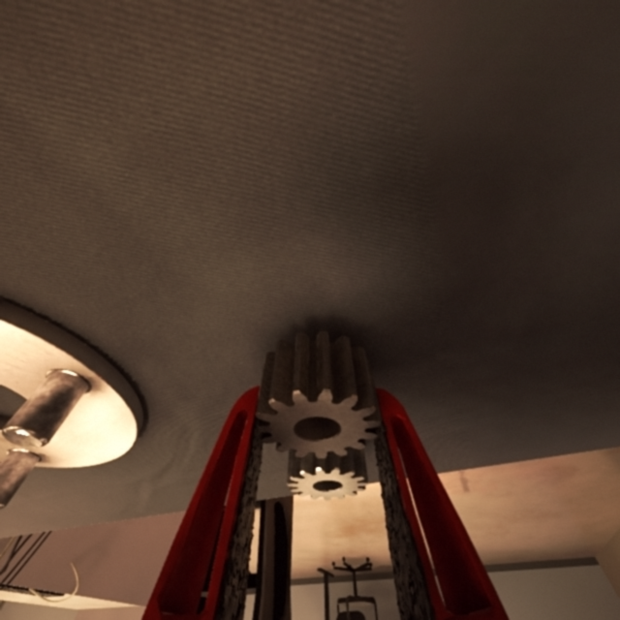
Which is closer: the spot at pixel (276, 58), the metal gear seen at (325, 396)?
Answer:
spot at pixel (276, 58)
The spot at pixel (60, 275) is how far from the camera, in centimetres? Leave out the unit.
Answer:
9.8
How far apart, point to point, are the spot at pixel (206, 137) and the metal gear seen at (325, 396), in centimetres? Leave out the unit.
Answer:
7.5
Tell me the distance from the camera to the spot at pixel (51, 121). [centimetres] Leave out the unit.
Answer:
7.0
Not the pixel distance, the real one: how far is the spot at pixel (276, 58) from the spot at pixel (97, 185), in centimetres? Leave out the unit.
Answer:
5.8
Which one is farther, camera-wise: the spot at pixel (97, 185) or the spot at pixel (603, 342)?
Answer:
spot at pixel (603, 342)
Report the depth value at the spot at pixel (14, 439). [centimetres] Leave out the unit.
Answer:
10.2
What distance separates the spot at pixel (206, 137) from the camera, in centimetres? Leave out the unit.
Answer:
7.2
